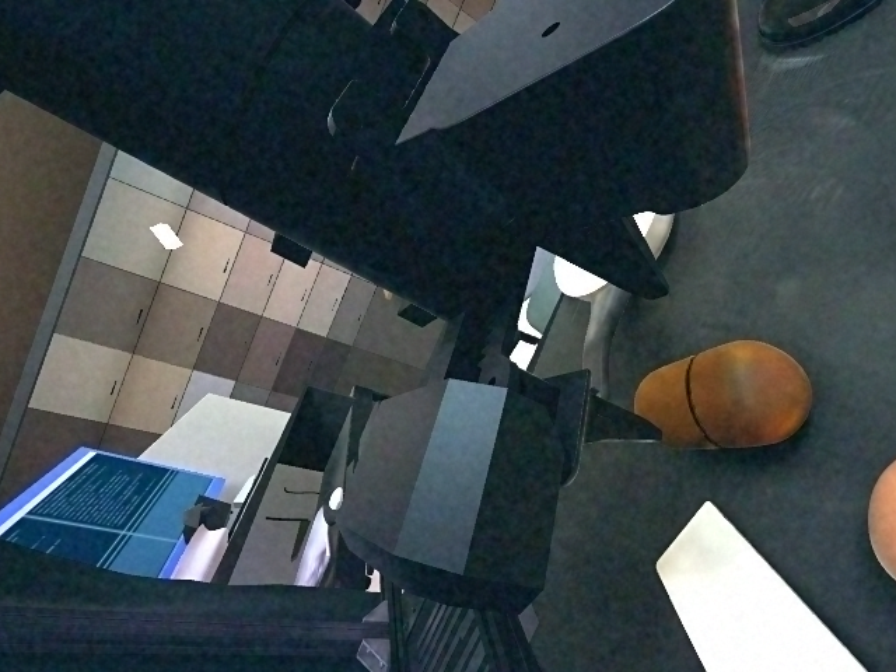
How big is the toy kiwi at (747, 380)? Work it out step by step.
Actual size ≈ 4.1 cm
Edges: (737, 341), (763, 444)
Size in pixels = √((763 − 737)² + (444 − 341)²) = 106 px
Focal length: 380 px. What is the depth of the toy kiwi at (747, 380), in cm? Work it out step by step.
Depth = focal length × actual size ÷ size in pixels = 380 × 4.1 ÷ 106 = 14.7 cm
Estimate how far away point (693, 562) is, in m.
0.174
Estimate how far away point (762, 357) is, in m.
0.146
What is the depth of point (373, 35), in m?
0.082
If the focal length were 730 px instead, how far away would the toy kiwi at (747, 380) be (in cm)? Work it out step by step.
Depth = focal length × actual size ÷ size in pixels = 730 × 4.1 ÷ 106 = 28.2 cm
